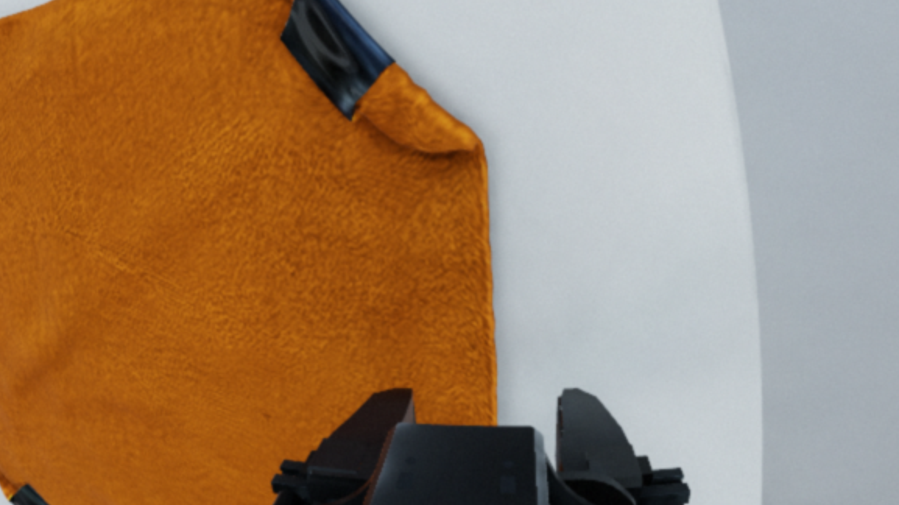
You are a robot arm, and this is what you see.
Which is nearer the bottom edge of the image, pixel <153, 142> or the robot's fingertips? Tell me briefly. The robot's fingertips are closer to the bottom edge than pixel <153, 142>.
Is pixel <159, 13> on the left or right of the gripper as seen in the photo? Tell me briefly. Hmm, left.
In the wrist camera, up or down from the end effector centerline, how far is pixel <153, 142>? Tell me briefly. About 3.1 inches up.
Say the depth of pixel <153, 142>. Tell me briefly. I'd estimate 7.0 inches.
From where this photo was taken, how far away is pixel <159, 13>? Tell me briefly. 6.8 inches or so.
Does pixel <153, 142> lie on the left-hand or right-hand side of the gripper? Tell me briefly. Left, as far as I can tell.
